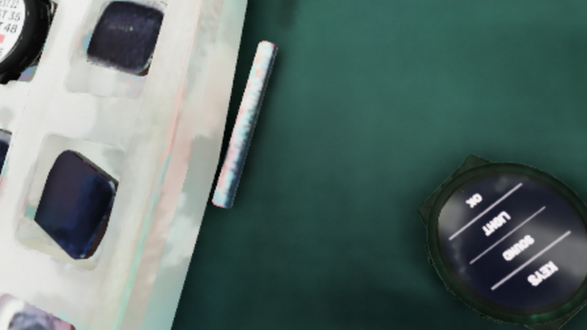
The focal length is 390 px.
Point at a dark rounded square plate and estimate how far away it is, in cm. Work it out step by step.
Pixel: (86, 211)
Endpoints: (61, 248), (91, 160)
Apparent span = √((91 − 61)² + (248 − 160)²) = 93 px
True span ≈ 4.1 cm
Distance from the camera = focal length × true span / apparent span = 390 × 4.1 / 93 = 17.2 cm
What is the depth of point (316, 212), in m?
0.17
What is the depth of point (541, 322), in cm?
12.5
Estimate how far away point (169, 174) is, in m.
0.16
